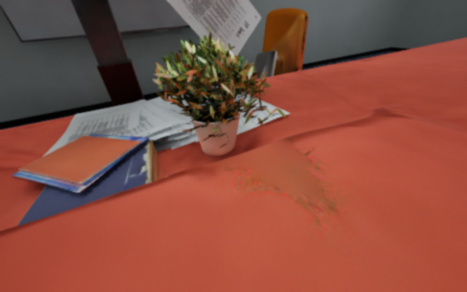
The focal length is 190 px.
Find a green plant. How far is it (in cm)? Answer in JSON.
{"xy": [214, 141], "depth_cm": 41.7}
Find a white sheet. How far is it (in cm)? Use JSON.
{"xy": [171, 130], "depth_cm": 53.8}
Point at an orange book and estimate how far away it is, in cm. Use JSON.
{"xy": [59, 164], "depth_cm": 38.1}
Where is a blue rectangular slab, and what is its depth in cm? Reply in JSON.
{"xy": [57, 183], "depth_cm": 33.6}
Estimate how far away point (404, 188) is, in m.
0.288
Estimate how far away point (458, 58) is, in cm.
103.3
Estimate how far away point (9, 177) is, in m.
0.439
